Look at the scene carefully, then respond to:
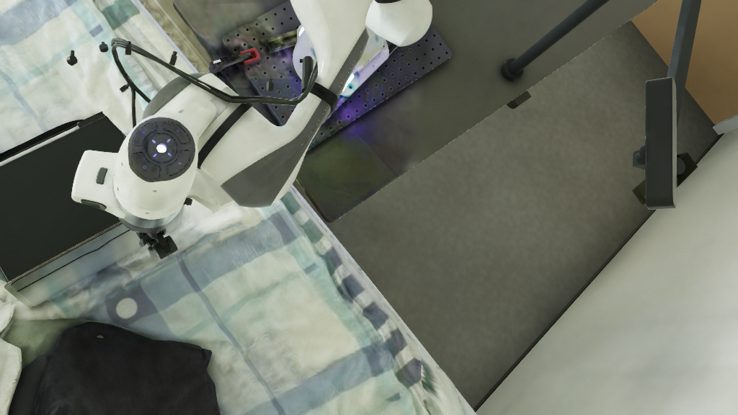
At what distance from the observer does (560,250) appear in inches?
105.54

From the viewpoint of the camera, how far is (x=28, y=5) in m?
1.32

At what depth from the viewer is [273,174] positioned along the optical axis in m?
0.85

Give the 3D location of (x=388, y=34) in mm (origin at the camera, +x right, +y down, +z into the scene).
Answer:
(34, -305, 1318)

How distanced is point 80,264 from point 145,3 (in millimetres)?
1498

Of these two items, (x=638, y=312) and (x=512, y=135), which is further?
(x=512, y=135)

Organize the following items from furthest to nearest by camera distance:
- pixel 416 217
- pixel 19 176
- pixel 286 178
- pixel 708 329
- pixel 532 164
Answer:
pixel 532 164
pixel 416 217
pixel 708 329
pixel 19 176
pixel 286 178

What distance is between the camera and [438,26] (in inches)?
71.52

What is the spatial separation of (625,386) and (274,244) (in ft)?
3.28

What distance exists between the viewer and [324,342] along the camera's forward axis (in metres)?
1.35

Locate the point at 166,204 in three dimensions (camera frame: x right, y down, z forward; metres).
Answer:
(-0.228, -0.003, 0.838)

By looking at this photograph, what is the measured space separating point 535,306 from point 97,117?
1736 mm

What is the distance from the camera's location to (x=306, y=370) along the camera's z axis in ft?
4.41

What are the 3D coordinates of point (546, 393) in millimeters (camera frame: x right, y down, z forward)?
(508, 533, 2132)

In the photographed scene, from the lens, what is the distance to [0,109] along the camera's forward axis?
1.27 m

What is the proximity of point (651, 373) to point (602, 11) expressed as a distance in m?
0.94

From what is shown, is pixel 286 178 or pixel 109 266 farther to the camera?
pixel 109 266

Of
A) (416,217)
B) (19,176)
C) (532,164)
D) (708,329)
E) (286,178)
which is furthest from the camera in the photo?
(532,164)

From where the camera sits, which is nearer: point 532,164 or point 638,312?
point 638,312

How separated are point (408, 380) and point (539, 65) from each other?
2.997 feet

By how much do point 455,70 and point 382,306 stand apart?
668 mm

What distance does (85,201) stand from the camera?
892mm

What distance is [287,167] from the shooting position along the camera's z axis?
86.2cm
